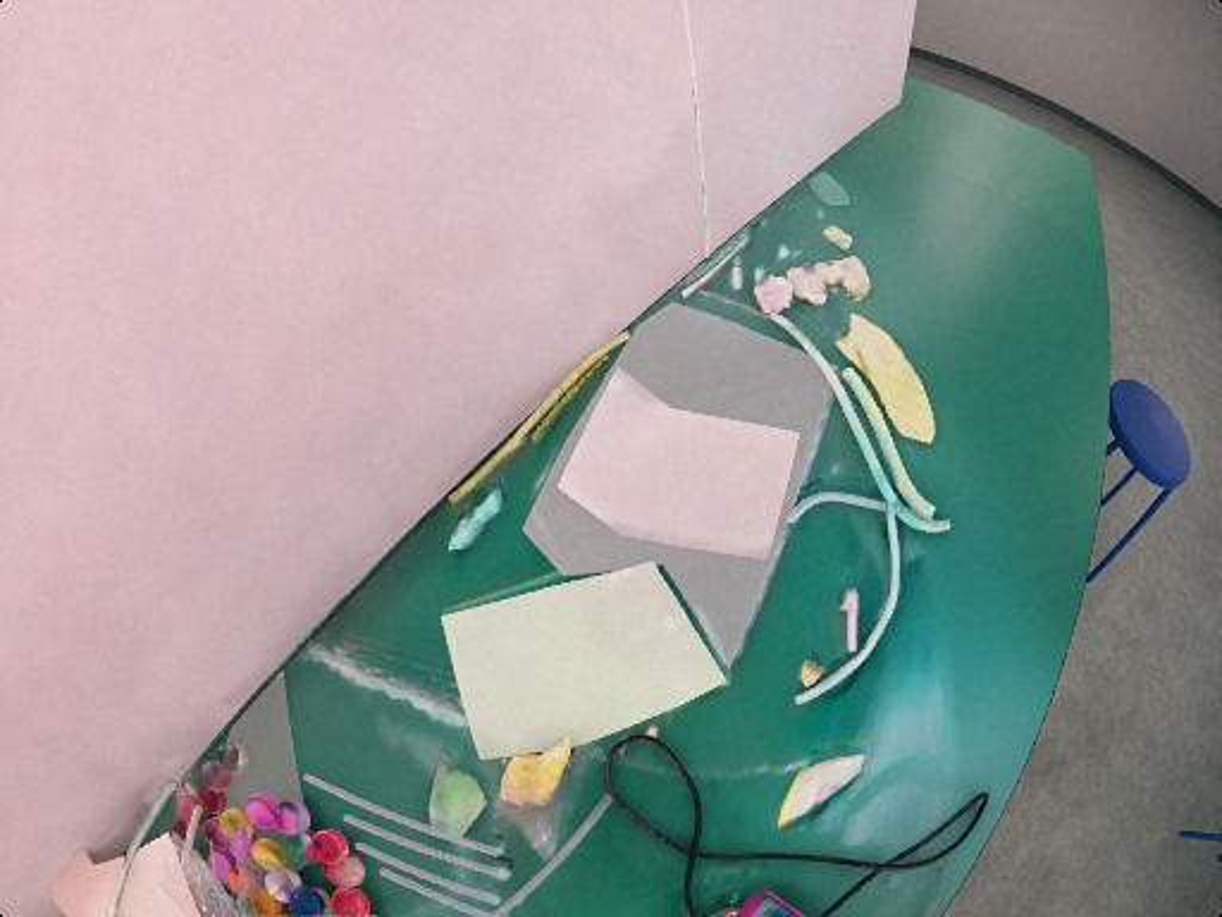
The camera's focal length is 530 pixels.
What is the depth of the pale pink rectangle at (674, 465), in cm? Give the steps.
Physical size ~ 22.4 cm
Edge pixels: (580, 420), (787, 519)
Apparent size = sqrt((787 - 580)**2 + (519 - 420)**2) = 229 px
Depth = focal length * physical size / apparent size = 530 * 22.4 / 229 = 51.8 cm
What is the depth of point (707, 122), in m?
0.505
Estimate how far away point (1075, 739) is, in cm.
81.8
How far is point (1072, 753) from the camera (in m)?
0.800
